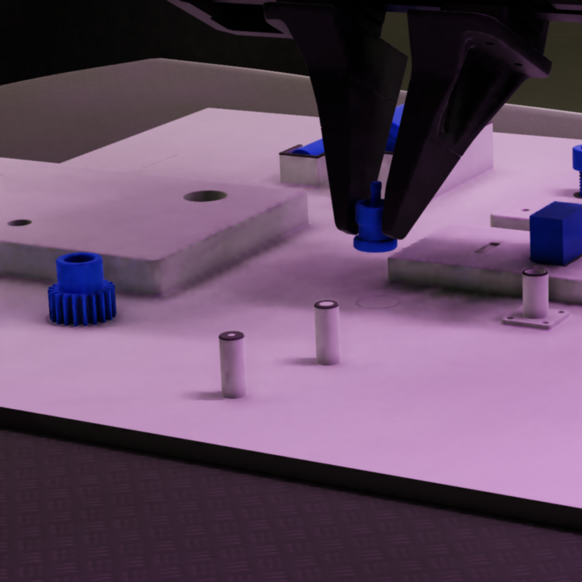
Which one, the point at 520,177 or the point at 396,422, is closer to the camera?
the point at 396,422

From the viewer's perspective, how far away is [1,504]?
0.61 meters

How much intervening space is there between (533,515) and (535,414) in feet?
0.21

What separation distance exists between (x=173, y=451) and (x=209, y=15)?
0.21 meters

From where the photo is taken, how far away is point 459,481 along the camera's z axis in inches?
23.29

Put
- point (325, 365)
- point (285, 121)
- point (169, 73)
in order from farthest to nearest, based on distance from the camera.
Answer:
point (169, 73) → point (285, 121) → point (325, 365)

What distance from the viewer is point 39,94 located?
113.8 cm

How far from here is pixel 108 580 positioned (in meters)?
0.56

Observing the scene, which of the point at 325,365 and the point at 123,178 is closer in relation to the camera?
the point at 325,365

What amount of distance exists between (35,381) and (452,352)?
0.13 m

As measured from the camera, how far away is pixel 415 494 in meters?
0.59

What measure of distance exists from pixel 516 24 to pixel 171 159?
0.900 ft

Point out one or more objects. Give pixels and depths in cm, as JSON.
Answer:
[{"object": "blue block", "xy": [551, 224], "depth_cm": 74.8}]

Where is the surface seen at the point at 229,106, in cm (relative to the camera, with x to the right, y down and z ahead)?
(-3.0, -9.1, 109.4)

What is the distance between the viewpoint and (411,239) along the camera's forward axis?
2.699ft

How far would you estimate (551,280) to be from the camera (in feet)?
2.42

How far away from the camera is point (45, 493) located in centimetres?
61.3

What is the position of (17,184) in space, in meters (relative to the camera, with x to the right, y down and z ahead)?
(-0.108, -0.042, 0.872)
